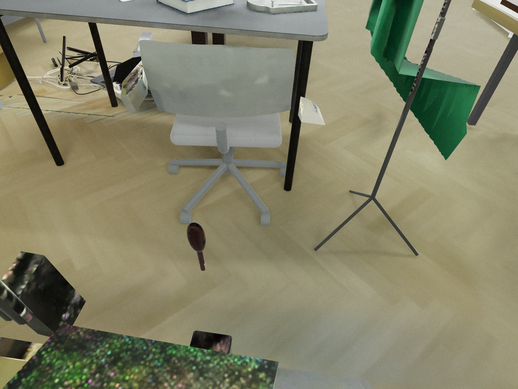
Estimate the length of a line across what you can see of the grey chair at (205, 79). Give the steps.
Real span ~ 44.0 cm
Edge pixels: (145, 76), (292, 85)
Span in the image = sqrt((292 - 145)**2 + (85 - 76)**2) = 147 px
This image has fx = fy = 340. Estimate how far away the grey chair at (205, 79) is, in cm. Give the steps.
Distance = focal length * real span / span in the image = 340 * 44.0 / 147 = 101.8 cm
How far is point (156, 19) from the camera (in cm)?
119.7
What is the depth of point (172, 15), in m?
1.238
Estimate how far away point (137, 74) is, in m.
1.006
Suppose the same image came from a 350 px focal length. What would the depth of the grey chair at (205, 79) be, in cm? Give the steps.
Distance = focal length * real span / span in the image = 350 * 44.0 / 147 = 104.8 cm
